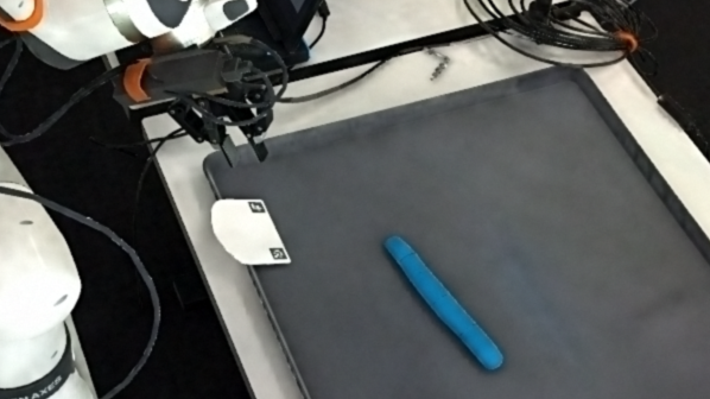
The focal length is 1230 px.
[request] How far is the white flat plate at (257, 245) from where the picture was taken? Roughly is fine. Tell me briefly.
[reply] 1.7 m from the camera.
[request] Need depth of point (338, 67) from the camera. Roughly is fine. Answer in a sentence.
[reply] The depth is 1.9 m.
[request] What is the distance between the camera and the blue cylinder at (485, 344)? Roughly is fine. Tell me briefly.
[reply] Looks like 1.6 m.
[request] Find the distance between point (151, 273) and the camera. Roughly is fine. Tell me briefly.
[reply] Maybe 2.5 m.
